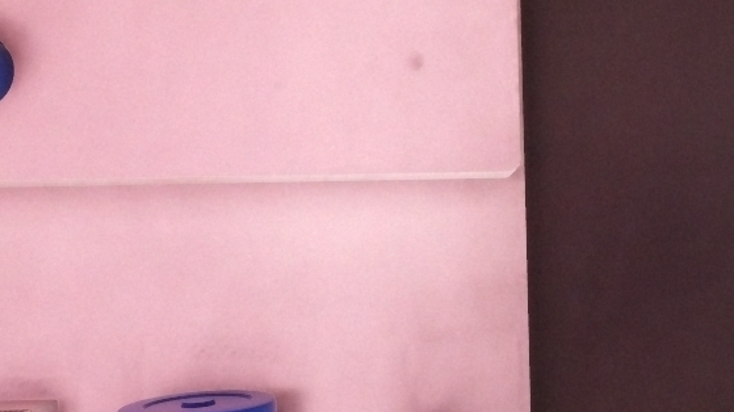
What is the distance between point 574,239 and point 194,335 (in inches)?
3.67

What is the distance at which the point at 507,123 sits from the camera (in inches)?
7.20

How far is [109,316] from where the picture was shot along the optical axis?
0.202 metres

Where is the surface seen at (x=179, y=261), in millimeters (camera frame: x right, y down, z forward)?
(-43, 13, 201)

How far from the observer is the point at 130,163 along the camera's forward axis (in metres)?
0.189

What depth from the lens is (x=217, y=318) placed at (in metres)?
0.200

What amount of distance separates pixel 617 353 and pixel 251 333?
0.288ft

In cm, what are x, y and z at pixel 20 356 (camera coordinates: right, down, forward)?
(-8.0, 3.5, 20.3)

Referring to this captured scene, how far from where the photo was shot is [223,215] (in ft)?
0.659

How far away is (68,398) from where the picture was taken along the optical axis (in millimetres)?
201

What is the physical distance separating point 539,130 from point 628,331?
0.054m

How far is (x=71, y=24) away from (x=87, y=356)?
7.5 cm

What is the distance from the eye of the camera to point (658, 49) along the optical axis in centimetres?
20.1

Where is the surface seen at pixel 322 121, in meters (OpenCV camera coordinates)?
(-0.010, -0.019, 0.186)

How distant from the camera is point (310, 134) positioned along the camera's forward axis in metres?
0.186

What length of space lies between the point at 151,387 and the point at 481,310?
0.079 meters

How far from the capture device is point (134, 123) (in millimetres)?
190

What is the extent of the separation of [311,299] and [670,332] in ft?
0.286
